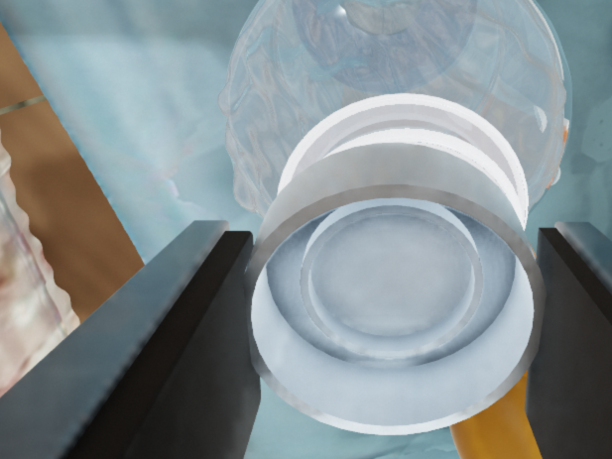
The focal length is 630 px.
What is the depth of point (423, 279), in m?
0.079
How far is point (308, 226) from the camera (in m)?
0.076
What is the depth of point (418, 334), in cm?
8.2
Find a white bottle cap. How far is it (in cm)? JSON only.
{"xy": [385, 285], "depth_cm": 7.9}
